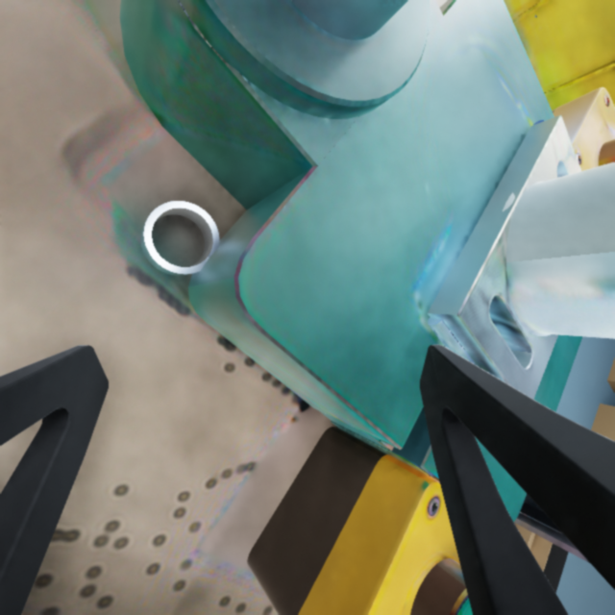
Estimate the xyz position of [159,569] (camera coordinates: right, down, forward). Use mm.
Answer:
(-53, 94, 122)

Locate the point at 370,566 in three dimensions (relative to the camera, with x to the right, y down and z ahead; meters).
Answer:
(0.020, 0.081, 0.107)

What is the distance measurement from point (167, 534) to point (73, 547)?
0.029m

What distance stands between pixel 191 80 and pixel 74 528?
0.138m

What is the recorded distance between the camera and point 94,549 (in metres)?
0.112

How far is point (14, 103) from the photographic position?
97 millimetres

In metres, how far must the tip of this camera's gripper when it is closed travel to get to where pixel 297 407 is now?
0.069

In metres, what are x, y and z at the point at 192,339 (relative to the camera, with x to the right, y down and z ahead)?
(-0.042, 0.012, 0.125)

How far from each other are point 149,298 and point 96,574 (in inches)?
3.62

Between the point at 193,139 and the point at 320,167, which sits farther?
the point at 193,139

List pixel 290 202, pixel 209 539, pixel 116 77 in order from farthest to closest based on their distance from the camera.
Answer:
pixel 209 539
pixel 116 77
pixel 290 202

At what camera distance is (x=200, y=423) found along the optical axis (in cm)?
12.8

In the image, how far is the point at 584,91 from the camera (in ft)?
0.786

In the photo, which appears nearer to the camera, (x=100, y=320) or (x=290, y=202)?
(x=290, y=202)

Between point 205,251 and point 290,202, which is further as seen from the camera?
point 205,251

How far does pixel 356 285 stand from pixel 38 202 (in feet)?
0.316

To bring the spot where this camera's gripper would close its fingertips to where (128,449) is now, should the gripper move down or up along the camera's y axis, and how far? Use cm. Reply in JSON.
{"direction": "down", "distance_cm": 3.4}

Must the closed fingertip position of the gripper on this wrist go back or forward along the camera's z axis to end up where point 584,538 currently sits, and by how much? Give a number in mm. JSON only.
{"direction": "back", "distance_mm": 48}

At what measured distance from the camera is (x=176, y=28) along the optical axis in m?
0.080

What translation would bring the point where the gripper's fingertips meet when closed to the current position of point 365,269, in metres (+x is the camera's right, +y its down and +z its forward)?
(0.028, -0.025, 0.014)

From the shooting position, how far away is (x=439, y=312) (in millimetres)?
107

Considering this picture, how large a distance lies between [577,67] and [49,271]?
328 millimetres

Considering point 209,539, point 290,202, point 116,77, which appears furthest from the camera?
point 209,539

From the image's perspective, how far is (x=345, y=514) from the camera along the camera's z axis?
0.124 m

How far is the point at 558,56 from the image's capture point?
0.234 metres

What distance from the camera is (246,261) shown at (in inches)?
3.21

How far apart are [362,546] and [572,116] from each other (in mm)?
235
